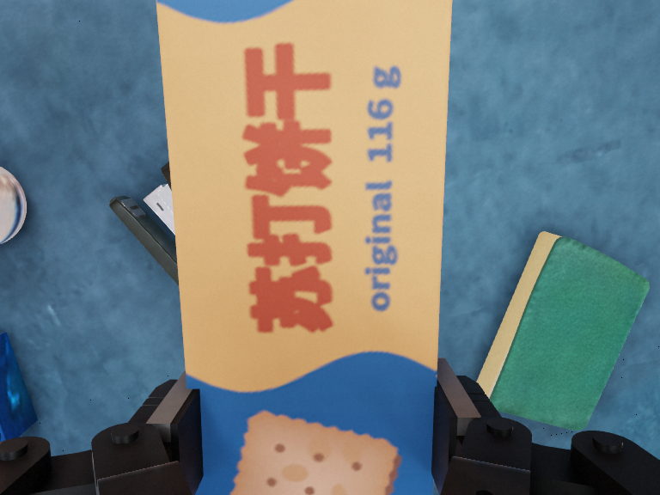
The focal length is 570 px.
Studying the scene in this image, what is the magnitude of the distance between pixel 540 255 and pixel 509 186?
0.050 m

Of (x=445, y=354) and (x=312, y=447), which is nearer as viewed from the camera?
(x=312, y=447)

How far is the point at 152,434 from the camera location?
4.27 inches

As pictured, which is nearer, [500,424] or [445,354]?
[500,424]

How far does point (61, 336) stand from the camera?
38.4cm

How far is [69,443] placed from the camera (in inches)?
15.52

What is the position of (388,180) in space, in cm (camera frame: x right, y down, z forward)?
(1.3, -1.5, 12.3)

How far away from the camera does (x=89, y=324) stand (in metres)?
0.383

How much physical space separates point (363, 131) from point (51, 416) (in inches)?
14.33

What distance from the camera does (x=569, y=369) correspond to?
36.2 centimetres

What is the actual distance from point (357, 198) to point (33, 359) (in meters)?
0.345

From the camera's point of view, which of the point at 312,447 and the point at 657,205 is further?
the point at 657,205

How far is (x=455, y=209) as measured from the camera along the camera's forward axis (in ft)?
1.235

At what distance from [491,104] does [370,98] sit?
27.2 cm

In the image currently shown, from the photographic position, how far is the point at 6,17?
35.5cm

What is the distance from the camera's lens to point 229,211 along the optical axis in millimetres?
124

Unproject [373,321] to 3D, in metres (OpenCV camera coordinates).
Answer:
(0.010, 0.017, 0.129)
